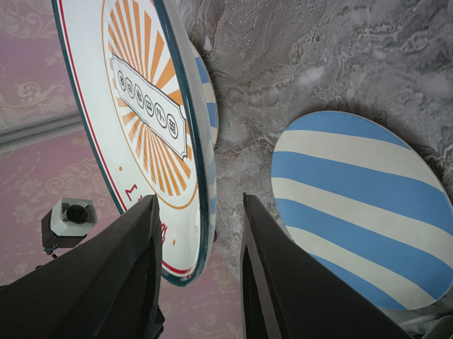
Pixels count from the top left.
Operator: Figure out the distance from the fingertips to point (102, 138). In centimetres, please. Format: JSON
Robot: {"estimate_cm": 17.4}
Operator: left or right for point (430, 170)
Format: JSON
Robot: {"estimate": "right"}
Operator: Am I, at my fingertips, closer than 10 centimeters to point (268, 65)? Format: JSON
Robot: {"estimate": false}
Operator: Please estimate how far point (430, 170) lies ahead of the gripper tips along its pointing axis. In centimetres, please. Format: JSON
Robot: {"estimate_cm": 10.6}
